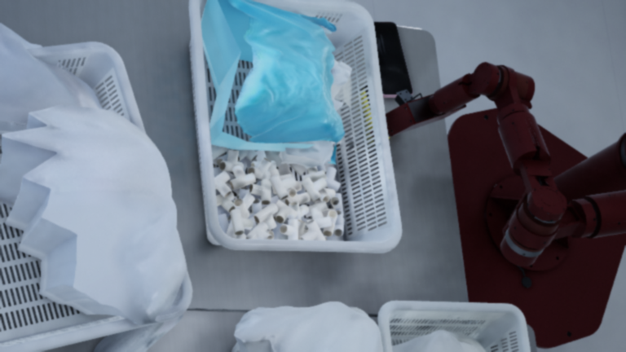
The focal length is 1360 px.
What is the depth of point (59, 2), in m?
2.445
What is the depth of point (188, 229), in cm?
240.2
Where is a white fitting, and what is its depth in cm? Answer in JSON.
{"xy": [279, 184], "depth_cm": 244.9}
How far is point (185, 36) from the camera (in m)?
2.535
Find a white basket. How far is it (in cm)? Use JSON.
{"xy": [28, 342], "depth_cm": 206.6}
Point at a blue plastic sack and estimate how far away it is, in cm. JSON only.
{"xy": [296, 61], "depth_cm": 236.4}
